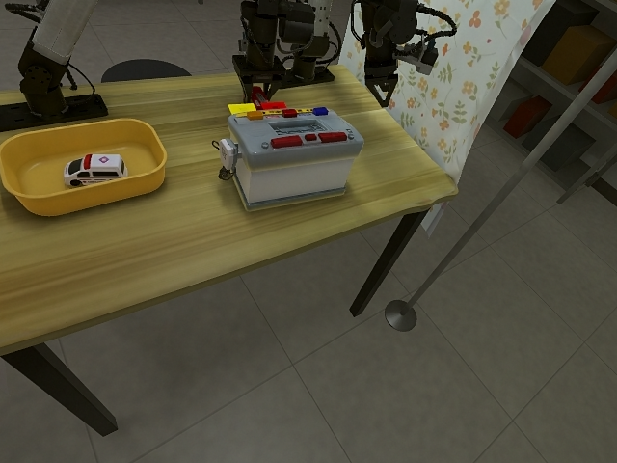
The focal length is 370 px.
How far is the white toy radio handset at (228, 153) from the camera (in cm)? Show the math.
Actual size ≈ 5.4 cm
Opposite edges: (228, 138), (228, 169)
Apparent size = 169 - 138 = 31 px
Depth = focal length * actual size / apparent size = 370 * 5.4 / 31 = 64.5 cm
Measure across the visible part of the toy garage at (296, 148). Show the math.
Actual size ≈ 18.9 cm
Opposite edges: (293, 108), (302, 202)
Apparent size = sqrt((302 - 293)^2 + (202 - 108)^2) = 94 px
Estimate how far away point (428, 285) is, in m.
1.325
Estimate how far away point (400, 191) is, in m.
0.890
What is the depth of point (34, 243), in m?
0.595
